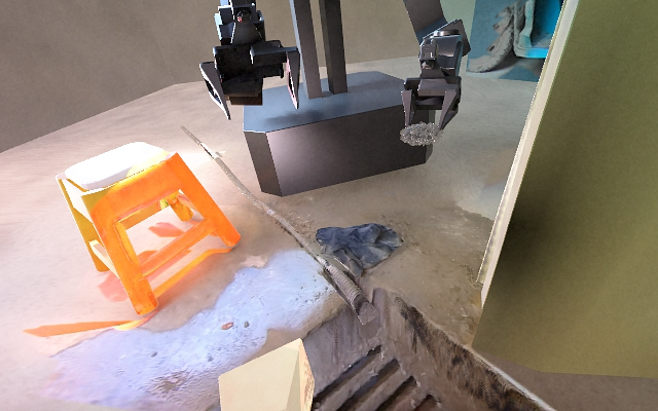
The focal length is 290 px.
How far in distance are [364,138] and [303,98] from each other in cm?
33.2

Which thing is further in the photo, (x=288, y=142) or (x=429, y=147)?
(x=429, y=147)

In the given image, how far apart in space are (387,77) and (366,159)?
0.470m

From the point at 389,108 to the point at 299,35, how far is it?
0.378 m

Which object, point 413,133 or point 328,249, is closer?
point 413,133

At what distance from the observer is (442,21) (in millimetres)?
805

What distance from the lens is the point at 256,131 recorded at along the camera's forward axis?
789 mm

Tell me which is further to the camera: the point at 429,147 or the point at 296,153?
the point at 429,147

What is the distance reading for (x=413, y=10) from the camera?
0.803m

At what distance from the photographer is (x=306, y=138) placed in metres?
0.807

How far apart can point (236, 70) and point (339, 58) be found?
1.983 feet

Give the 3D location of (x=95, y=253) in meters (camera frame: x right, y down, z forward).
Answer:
(-0.577, 0.118, 0.706)

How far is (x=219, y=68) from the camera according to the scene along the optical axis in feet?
1.465

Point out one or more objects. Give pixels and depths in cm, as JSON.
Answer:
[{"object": "dark grey rag", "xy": [369, 237], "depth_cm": 69.8}, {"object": "plastic stool", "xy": [119, 203], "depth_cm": 56.5}]

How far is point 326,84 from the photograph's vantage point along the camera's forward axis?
3.878 ft

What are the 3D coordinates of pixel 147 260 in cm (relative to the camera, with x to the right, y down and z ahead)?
(-38.8, 11.8, 61.2)

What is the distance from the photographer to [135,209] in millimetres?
586

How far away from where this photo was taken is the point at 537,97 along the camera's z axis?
37.8 centimetres
